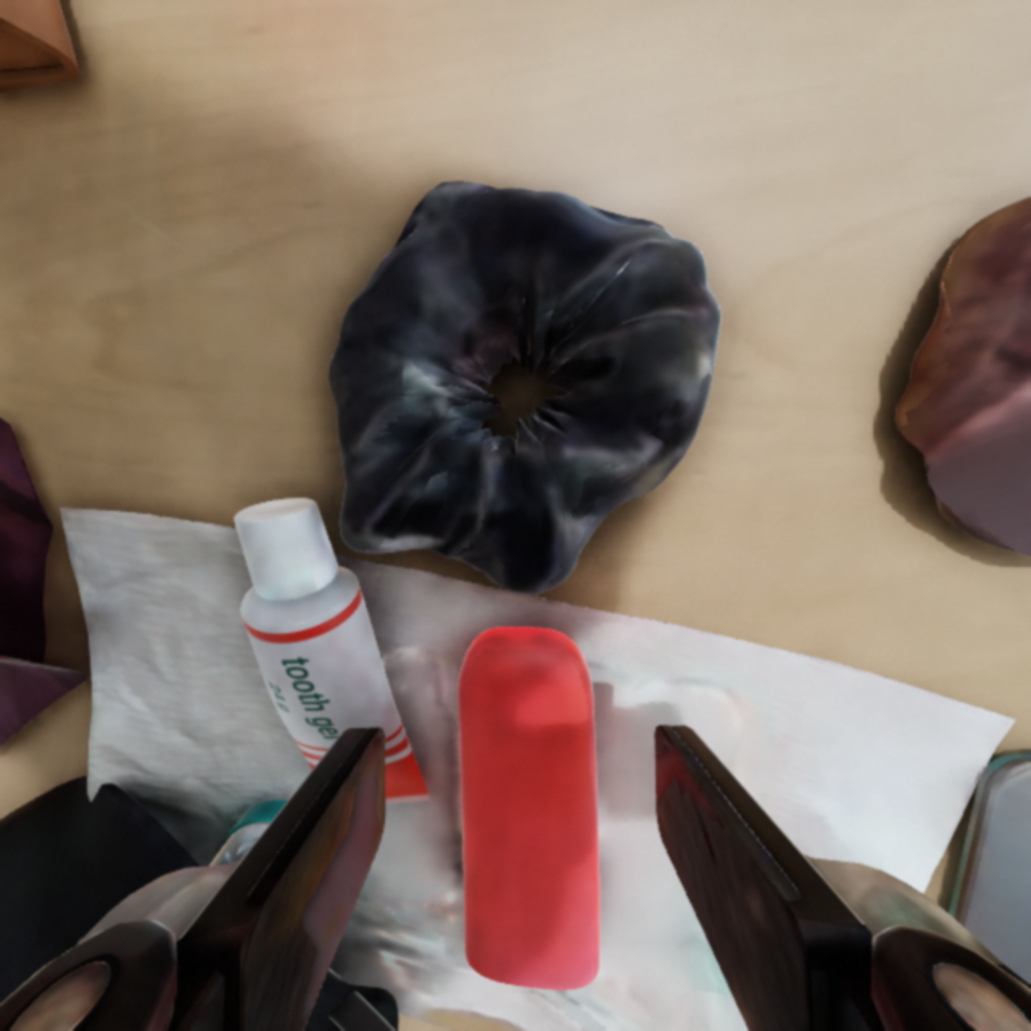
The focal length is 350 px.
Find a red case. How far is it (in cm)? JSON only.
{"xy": [530, 791], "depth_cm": 9.2}
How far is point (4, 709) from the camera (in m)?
0.11
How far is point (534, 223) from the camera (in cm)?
7.4
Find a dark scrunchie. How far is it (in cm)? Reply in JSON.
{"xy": [514, 503], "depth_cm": 7.8}
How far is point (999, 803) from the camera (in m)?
0.11
